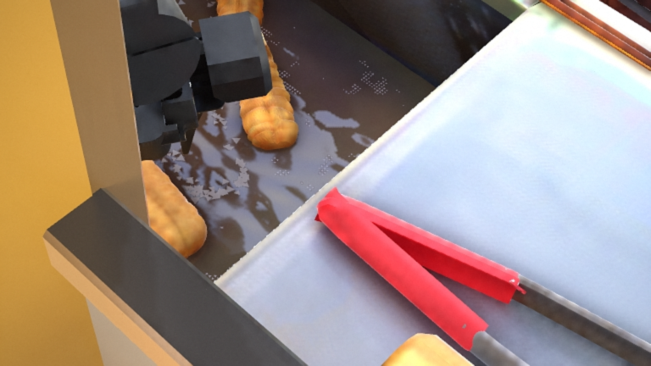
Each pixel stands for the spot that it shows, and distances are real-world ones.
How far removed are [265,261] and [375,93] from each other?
12.00 inches

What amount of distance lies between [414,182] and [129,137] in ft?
1.079

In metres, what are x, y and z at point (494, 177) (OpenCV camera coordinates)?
(0.108, -0.004, 0.589)

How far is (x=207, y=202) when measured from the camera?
72.9cm

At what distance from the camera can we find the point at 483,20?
72.3 cm

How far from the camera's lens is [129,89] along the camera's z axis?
259mm

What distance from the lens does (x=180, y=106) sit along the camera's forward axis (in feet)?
1.747

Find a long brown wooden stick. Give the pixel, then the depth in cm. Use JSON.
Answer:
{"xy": [618, 37], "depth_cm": 66.2}

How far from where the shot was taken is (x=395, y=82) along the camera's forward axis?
32.19 inches

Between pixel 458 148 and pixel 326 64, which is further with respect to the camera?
pixel 326 64

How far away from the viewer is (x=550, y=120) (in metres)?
0.620

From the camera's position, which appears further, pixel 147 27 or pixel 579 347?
pixel 579 347

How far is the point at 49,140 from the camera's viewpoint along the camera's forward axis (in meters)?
0.244

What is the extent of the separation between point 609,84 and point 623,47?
1.30 inches

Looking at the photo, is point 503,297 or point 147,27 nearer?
point 147,27

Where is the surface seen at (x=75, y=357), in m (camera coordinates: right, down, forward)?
(-0.090, 0.062, 0.332)

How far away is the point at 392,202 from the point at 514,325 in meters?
0.105

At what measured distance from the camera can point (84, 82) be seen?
241mm
